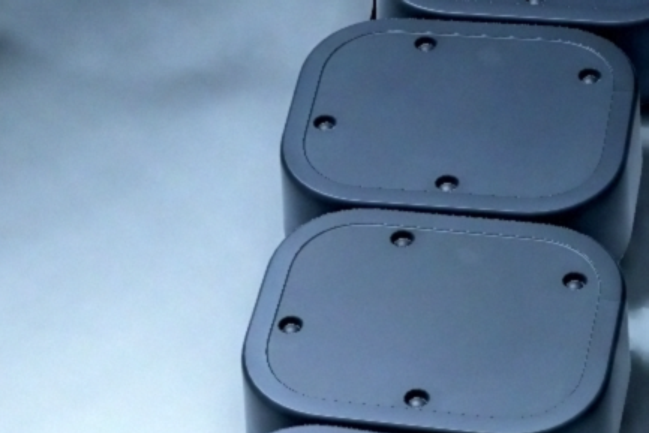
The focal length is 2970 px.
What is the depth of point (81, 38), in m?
0.585
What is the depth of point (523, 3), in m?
0.546
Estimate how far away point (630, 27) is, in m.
0.539
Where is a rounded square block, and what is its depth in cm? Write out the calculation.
Location: (373, 146)
Edge pixels: (286, 122), (641, 147)
Span in the image = √((641 − 286)² + (147 − 122)²) = 356 px
True span ≈ 6.3 cm
Depth = focal length × true span ÷ span in the image = 2970 × 6.3 ÷ 356 = 52.6 cm
